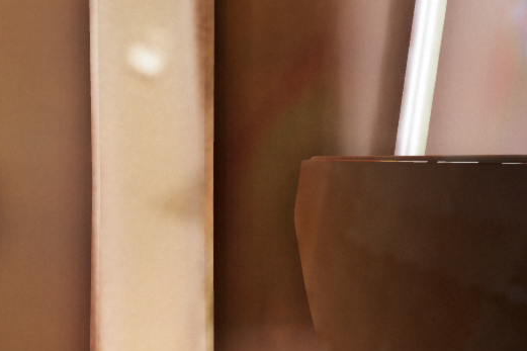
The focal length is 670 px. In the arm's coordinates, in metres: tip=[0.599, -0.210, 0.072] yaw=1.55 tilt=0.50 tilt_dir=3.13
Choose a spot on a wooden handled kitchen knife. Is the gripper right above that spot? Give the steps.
Wooden handled kitchen knife: pixel (134, 210)
Spot straight below the gripper: (147, 163)
Gap right in the picture ≈ -0.002 m
Gap up in the picture ≈ -0.008 m
Picture right, in the arm's axes = (cos(yaw), sin(yaw)) = (cos(1.55), sin(1.55)) = (0.021, 1.000)
Picture up, in the arm's axes = (-sin(yaw), cos(yaw)) = (-1.000, 0.021)
Move = gap right · picture right + gap up · picture up = -0.002 · (0.021, 1.000) + (-0.008) · (-1.000, 0.021) = (0.008, -0.002) m
Goal = tip + move = (0.599, -0.210) + (0.008, -0.002) = (0.607, -0.212) m
Length of the move = √(0.008² + (-0.002)²) = 0.008 m
Lined up (within 0.02 m)? 0.008 < 0.02, so yes
